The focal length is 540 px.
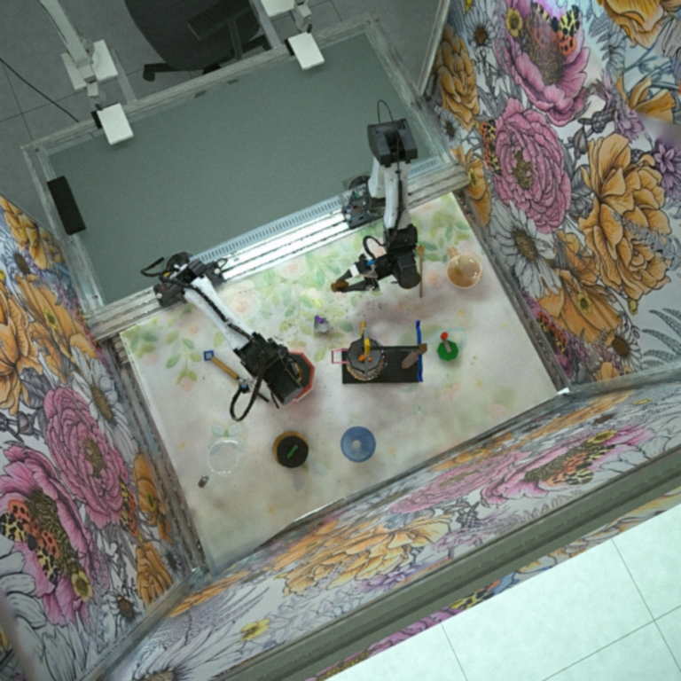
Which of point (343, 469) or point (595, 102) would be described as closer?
point (595, 102)

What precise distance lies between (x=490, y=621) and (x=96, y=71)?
246.1cm

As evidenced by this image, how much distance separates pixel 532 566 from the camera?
0.633 meters

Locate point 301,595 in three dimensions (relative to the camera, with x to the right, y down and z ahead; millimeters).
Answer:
(-66, 427, 904)

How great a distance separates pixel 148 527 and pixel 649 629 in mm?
2063

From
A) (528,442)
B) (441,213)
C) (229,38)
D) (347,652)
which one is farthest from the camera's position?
(229,38)

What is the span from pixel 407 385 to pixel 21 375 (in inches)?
38.29

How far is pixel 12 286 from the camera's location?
1209mm

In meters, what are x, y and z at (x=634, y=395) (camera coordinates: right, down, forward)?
(0.678, 0.126, 1.246)

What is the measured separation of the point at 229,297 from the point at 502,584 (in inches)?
46.96

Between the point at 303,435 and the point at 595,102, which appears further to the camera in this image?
the point at 303,435

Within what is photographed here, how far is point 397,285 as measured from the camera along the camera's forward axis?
5.361 feet

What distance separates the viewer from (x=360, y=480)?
1523 millimetres

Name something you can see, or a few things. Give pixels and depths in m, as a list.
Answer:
- blue dripper (366, 440): 1.500 m
- clear glass carafe (221, 457): 1.519 m
- pot lid (296, 451): 1.494 m
- dark grey octagonal container (362, 342): 1.397 m

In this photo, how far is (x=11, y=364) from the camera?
1047 mm

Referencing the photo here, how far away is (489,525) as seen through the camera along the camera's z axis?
2.757 feet

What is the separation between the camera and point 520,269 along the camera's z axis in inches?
64.16

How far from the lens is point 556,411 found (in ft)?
5.183
